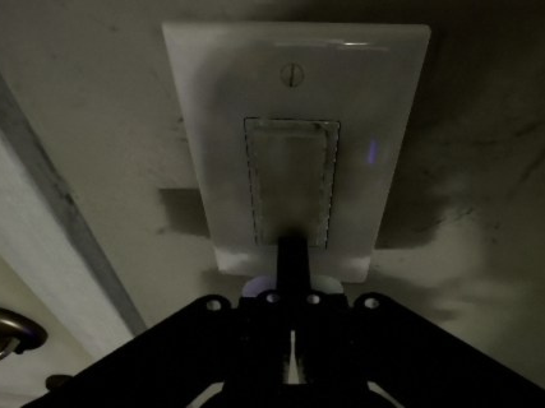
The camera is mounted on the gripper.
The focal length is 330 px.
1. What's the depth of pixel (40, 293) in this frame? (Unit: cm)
about 21.5 centimetres
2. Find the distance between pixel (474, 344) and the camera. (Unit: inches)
about 8.2 inches
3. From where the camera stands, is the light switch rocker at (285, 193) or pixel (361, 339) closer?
pixel (361, 339)
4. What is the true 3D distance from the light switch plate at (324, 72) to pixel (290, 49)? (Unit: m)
about 0.012 metres
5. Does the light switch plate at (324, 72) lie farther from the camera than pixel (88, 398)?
yes
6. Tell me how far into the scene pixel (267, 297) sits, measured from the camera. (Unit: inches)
about 4.3 inches
